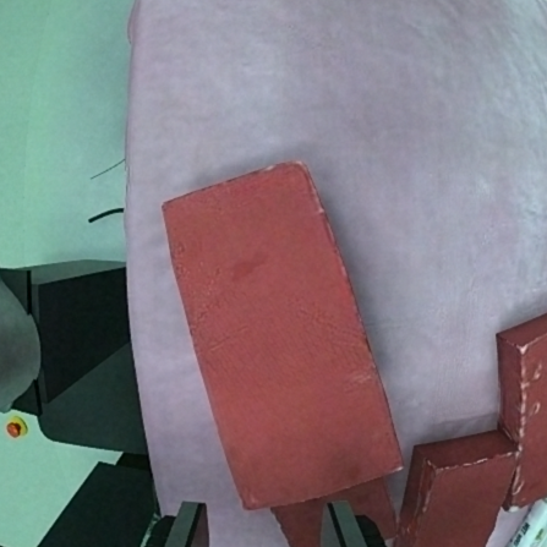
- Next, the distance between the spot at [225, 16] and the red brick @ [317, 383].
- around 35.1 centimeters
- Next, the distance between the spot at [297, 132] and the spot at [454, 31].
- around 23.2 centimeters
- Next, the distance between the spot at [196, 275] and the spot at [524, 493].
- around 44.8 centimeters
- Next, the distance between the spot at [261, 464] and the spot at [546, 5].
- around 65.0 centimeters
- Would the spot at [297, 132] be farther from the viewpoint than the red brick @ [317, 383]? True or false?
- true
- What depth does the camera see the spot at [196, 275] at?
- around 24.6 centimeters
